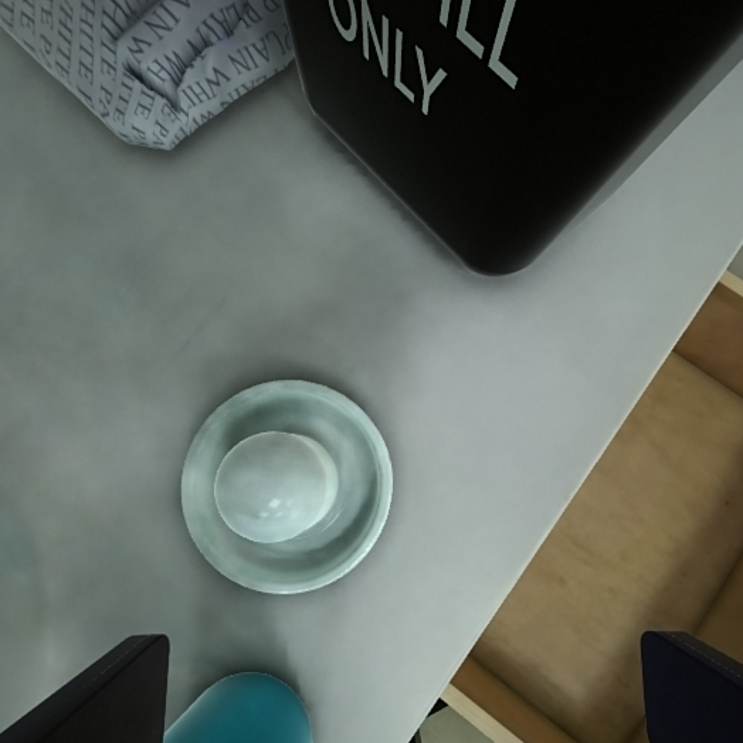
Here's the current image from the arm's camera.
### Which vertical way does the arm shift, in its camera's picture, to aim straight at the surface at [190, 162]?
up

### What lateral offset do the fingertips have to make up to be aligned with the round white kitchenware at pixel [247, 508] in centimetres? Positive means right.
-4.9

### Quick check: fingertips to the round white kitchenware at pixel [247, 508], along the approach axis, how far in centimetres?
4.2

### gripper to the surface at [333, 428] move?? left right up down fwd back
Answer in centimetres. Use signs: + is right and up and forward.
[-2.6, 5.6, 9.9]

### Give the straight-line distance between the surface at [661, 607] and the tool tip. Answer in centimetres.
39.2

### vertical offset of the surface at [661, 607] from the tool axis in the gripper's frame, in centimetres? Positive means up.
-10.0

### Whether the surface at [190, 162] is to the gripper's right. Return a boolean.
false

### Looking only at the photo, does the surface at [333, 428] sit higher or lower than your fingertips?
higher

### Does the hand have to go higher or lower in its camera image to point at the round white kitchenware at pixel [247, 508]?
up

